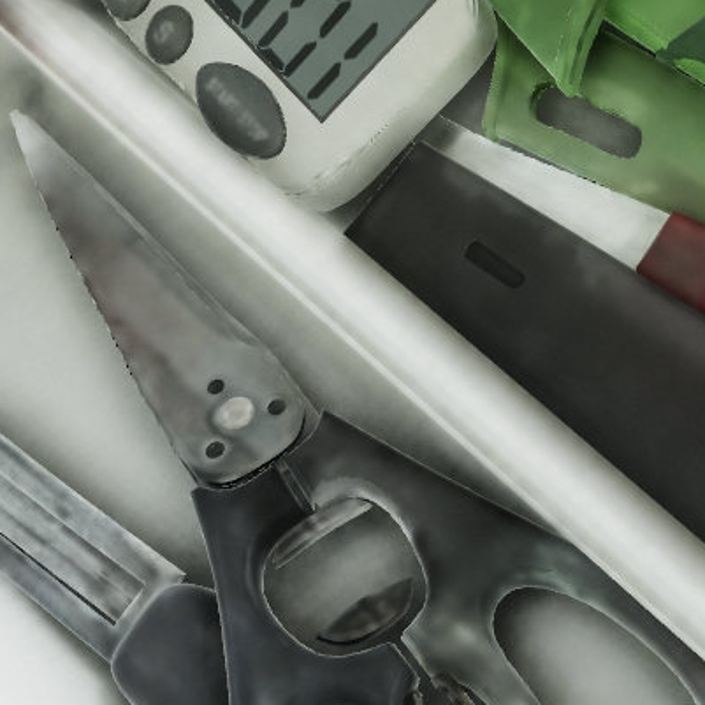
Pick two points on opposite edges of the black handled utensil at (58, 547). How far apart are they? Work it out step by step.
True size ≈ 2.1 cm
Edges: (19, 587), (97, 508)
Size in pixels = √((97 − 19)² + (587 − 508)²) = 111 px
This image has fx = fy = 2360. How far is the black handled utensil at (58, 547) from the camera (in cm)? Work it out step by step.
Depth = focal length × true size ÷ size in pixels = 2360 × 2.1 ÷ 111 = 44.6 cm
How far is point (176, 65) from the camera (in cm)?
46.6
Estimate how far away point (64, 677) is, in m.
0.427
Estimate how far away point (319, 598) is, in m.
0.431
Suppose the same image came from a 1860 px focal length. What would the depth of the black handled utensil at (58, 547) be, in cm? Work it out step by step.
Depth = focal length × true size ÷ size in pixels = 1860 × 2.1 ÷ 111 = 35.2 cm
